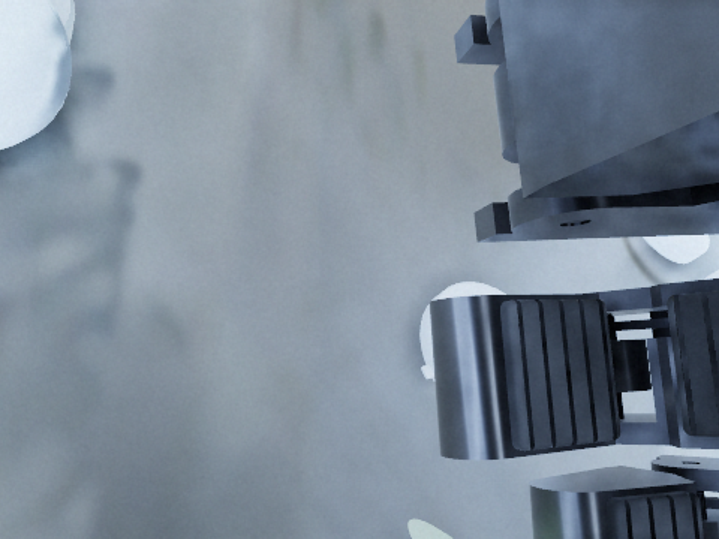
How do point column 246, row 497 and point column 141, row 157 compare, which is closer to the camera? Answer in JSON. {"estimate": "point column 246, row 497"}
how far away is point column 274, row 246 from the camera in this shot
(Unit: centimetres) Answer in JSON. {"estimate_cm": 18.9}
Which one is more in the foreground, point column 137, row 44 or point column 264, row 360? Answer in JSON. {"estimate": "point column 264, row 360"}
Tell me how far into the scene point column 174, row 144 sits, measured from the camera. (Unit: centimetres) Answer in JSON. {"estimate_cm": 19.0}
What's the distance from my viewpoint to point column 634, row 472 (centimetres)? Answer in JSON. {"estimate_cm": 10.2}
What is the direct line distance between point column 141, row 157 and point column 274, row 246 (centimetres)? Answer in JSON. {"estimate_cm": 4.7}
